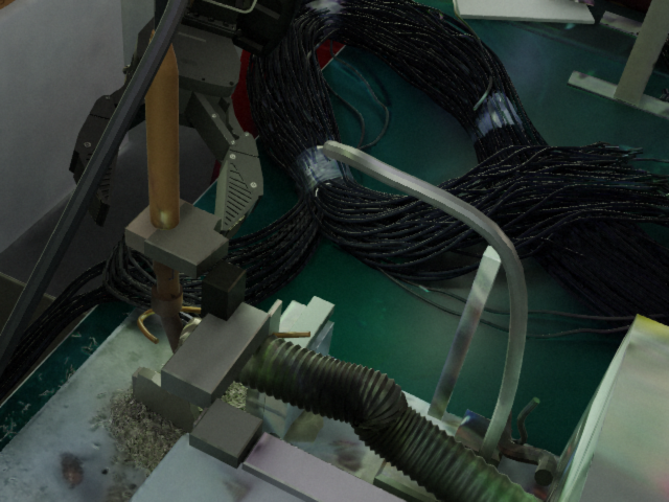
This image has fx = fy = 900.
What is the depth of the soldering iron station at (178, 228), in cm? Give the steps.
Actual span ≈ 5.8 cm
Edges: (125, 241), (221, 218)
Span in the image = √((221 - 125)² + (241 - 218)²) = 99 px
Depth = focal length · actual span / span in the image = 900 · 5.8 / 99 = 52.7 cm
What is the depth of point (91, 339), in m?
0.733
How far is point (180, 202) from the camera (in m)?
0.544
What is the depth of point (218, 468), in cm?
47.7
